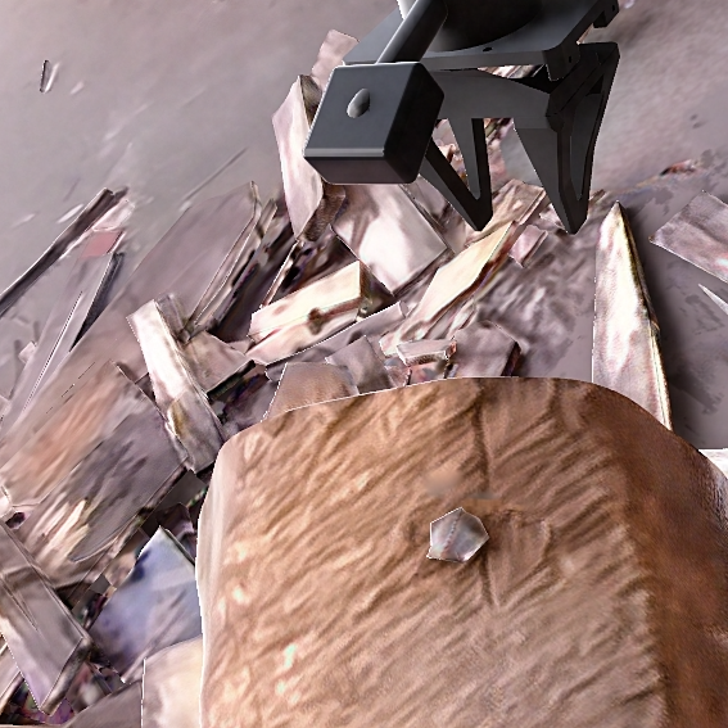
Point (3, 102) appears at a camera distance of 1.276 meters.
The pale kindling near (182, 414) appears at a camera distance of 0.732 meters.
The grey slat near (37, 634) appears at a camera distance of 0.650 meters.
The small grey flake near (450, 533) appears at a camera distance of 0.400 meters.
Point (281, 216) appears at a camera distance of 0.847 meters.
